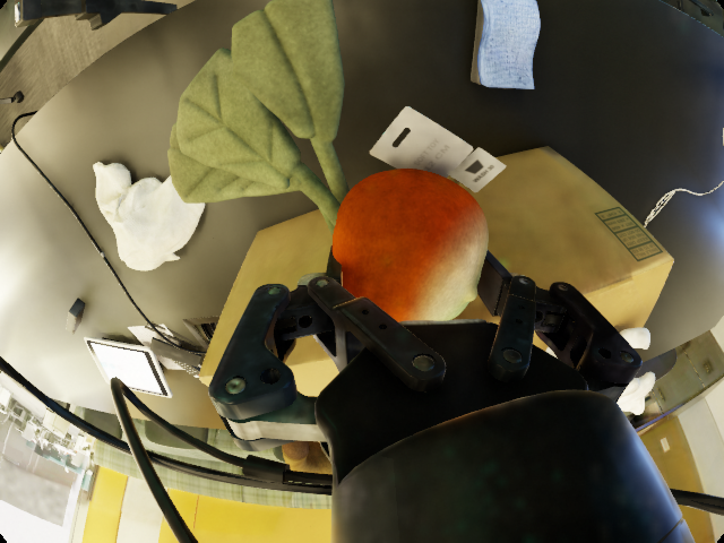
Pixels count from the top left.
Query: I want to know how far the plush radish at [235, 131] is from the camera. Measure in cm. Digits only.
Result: 13.1
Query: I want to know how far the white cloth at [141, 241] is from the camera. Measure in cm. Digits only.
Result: 39.0
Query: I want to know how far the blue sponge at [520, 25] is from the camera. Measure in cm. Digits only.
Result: 22.6
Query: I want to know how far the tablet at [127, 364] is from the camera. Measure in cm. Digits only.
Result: 66.5
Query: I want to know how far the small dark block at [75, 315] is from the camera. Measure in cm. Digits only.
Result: 52.9
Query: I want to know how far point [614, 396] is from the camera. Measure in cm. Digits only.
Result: 7.7
